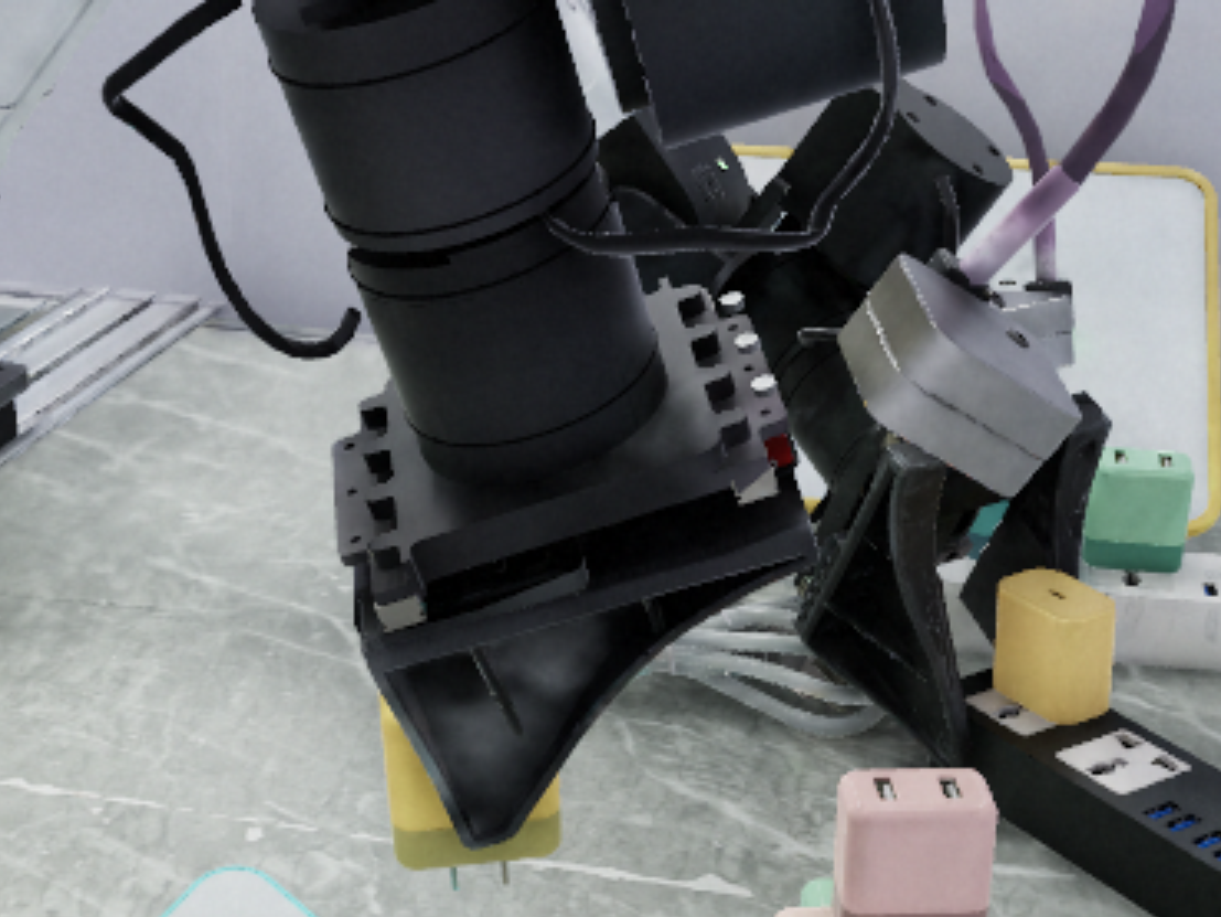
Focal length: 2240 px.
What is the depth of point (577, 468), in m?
0.467
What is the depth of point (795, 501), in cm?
47.6
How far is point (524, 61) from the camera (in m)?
0.424
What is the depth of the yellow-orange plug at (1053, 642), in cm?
82.3
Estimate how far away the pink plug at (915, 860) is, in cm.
61.0
